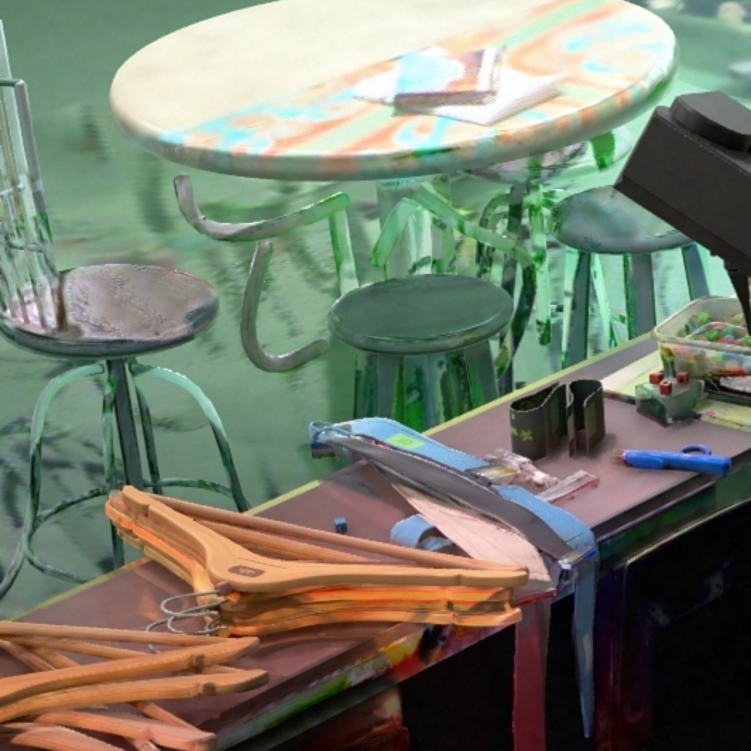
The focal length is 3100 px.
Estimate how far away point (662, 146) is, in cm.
281.0
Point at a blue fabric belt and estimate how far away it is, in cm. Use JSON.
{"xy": [388, 432], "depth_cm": 312.4}
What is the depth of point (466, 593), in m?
2.795
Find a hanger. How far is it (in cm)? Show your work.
Position in the image: (218, 683)
Edges: (5, 704), (268, 673)
Apparent size = sqrt((268 - 5)^2 + (704 - 673)^2) = 265 px
True size: about 22.5 cm
Distance = focal length * true size / apparent size = 3100 * 22.5 / 265 = 263.2 cm
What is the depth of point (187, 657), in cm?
267.5
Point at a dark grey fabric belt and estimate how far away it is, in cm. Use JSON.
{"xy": [432, 473], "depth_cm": 303.1}
